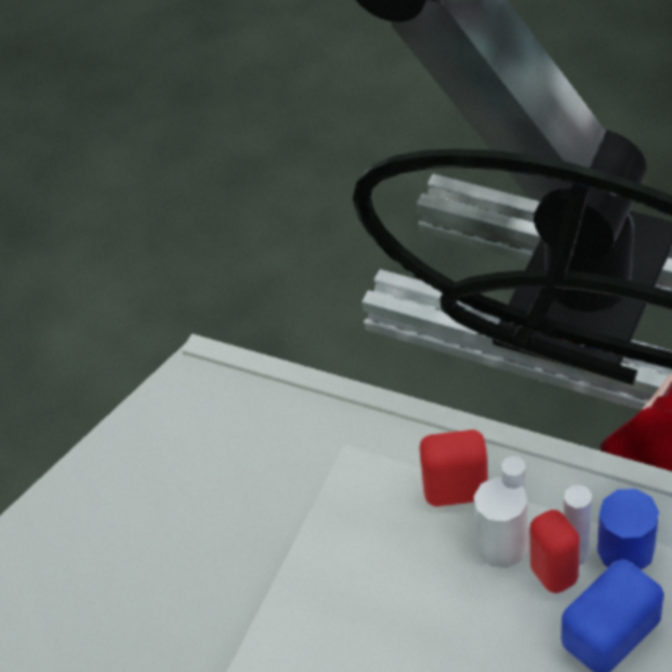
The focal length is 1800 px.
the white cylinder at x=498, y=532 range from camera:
0.530 m
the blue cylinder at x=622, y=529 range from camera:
0.524 m
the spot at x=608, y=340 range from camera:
0.508 m
